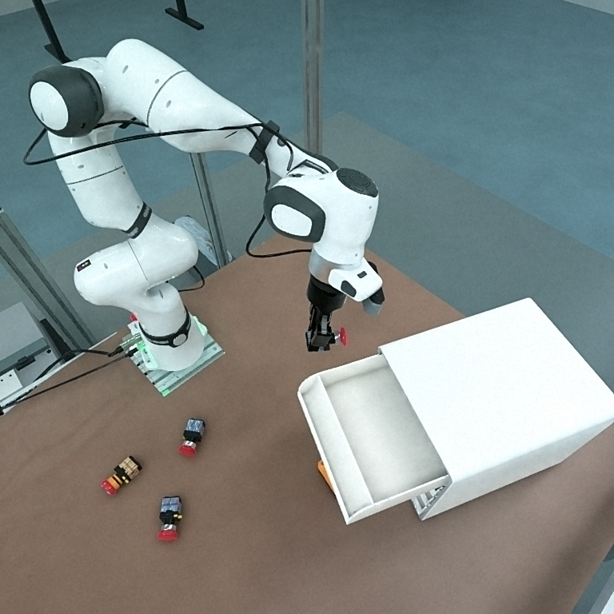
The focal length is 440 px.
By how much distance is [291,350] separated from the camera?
1223mm

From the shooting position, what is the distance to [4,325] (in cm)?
178.8

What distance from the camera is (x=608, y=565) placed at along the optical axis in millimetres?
1538

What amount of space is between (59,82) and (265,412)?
799 mm

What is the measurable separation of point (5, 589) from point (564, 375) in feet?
3.877

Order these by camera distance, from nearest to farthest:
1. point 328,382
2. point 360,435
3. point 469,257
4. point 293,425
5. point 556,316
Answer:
1. point 360,435
2. point 328,382
3. point 293,425
4. point 556,316
5. point 469,257

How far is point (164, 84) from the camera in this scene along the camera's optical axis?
66.1cm

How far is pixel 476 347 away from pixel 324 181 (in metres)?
0.463

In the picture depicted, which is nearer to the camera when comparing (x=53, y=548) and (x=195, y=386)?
(x=53, y=548)

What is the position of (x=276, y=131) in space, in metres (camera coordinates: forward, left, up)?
(0.752, 0.052, 0.299)

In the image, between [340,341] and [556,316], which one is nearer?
[340,341]

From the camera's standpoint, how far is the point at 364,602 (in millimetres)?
866

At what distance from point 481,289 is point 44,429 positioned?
2016 mm

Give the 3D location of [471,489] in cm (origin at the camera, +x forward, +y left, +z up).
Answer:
(85.1, -31.7, -35.3)

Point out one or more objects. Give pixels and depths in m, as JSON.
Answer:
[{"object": "white storage container", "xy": [495, 407], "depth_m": 0.801}]

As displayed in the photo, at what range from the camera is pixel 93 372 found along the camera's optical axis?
1.190 meters

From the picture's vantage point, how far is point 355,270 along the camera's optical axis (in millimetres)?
740

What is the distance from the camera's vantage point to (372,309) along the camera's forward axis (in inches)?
30.19
